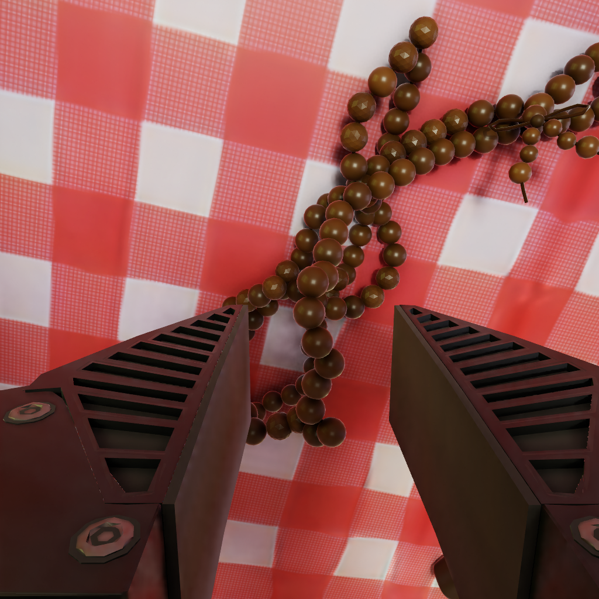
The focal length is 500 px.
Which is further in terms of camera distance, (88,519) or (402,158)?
(402,158)

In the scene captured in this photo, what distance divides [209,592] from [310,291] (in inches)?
2.80

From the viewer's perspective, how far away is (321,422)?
0.136 meters

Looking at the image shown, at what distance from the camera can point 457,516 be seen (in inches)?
2.59

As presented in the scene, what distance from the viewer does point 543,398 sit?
6.5 centimetres

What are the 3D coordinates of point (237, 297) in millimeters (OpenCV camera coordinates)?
(-21, -1, 169)

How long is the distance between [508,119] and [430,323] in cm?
8.4

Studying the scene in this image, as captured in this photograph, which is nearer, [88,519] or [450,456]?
[88,519]

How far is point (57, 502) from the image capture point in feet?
0.147

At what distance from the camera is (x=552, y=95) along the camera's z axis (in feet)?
0.468

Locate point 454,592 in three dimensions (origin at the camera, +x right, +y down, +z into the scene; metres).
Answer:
(0.068, 0.129, 0.220)

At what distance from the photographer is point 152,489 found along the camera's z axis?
4.7cm

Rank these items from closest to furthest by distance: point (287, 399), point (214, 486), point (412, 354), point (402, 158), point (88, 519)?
1. point (88, 519)
2. point (214, 486)
3. point (412, 354)
4. point (402, 158)
5. point (287, 399)

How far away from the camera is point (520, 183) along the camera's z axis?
139 millimetres

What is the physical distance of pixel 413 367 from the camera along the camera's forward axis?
90 mm

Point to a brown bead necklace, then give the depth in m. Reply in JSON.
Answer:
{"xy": [375, 178], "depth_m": 0.142}

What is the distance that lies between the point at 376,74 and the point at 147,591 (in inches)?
5.14
